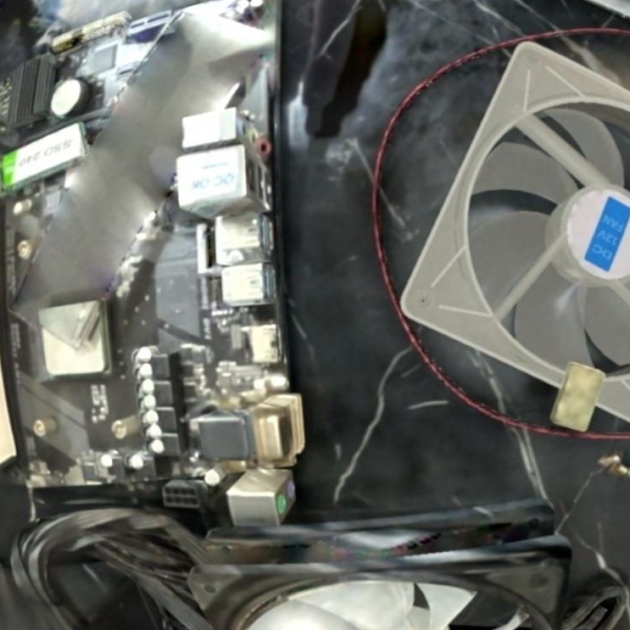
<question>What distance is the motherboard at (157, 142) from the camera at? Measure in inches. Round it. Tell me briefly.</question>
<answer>Maybe 8 inches.</answer>
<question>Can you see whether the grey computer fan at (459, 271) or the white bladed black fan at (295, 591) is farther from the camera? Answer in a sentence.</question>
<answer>I think the grey computer fan.</answer>
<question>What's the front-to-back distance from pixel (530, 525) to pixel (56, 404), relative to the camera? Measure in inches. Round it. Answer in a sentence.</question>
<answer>That's about 3 inches.</answer>
